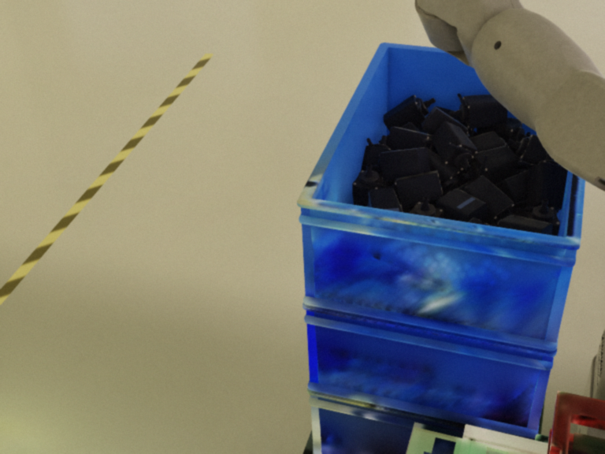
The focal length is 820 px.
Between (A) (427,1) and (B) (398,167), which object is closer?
(A) (427,1)

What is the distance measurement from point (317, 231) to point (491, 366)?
0.303 meters

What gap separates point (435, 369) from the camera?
113.5 cm

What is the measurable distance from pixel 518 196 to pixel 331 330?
336 mm

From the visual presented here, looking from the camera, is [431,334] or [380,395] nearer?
[431,334]

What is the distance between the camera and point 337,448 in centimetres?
131.5

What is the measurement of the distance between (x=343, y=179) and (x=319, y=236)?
153 millimetres

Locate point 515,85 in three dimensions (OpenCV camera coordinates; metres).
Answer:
(0.233, -0.155, 0.894)

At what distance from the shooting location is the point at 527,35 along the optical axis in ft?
2.968

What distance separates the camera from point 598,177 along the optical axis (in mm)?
774

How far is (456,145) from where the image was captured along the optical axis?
1.228 m

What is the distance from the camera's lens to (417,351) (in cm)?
112.3

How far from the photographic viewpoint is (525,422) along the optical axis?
3.759 ft

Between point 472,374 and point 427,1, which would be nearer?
point 427,1

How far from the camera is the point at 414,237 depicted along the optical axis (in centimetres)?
99.4

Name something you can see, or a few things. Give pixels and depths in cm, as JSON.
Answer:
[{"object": "green cover plate", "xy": [425, 438], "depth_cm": 97.7}, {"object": "black boxy component", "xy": [454, 141], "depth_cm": 123.3}]

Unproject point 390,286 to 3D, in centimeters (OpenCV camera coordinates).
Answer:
(11.5, 7.8, 106.7)

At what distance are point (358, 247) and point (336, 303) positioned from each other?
108 millimetres
